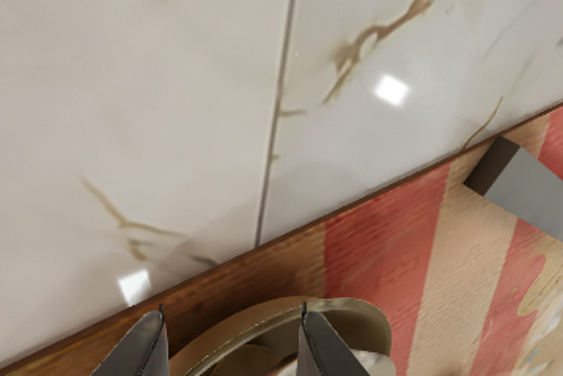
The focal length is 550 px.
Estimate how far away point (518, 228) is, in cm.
39.4
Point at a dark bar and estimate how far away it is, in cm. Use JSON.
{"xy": [496, 178], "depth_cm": 30.4}
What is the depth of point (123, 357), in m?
0.095
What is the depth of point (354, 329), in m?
0.297
